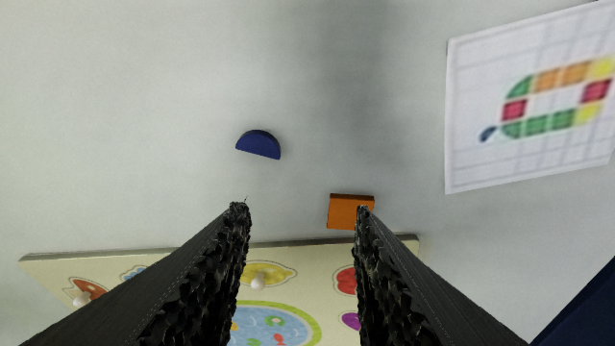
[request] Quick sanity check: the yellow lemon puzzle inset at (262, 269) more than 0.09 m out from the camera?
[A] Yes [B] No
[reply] [A] Yes
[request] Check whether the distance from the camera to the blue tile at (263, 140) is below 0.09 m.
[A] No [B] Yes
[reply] [A] No
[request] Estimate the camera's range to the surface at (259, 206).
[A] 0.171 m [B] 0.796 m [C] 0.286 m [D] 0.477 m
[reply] [A] 0.171 m
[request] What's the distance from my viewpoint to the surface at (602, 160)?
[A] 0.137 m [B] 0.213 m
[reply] [A] 0.137 m
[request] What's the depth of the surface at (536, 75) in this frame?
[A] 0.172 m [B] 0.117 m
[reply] [B] 0.117 m
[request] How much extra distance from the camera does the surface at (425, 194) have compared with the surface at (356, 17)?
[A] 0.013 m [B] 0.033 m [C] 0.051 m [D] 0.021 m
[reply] [C] 0.051 m
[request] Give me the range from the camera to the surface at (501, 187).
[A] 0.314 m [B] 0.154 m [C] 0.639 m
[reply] [B] 0.154 m
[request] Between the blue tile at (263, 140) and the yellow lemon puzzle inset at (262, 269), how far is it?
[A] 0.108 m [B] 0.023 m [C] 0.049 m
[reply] [A] 0.108 m
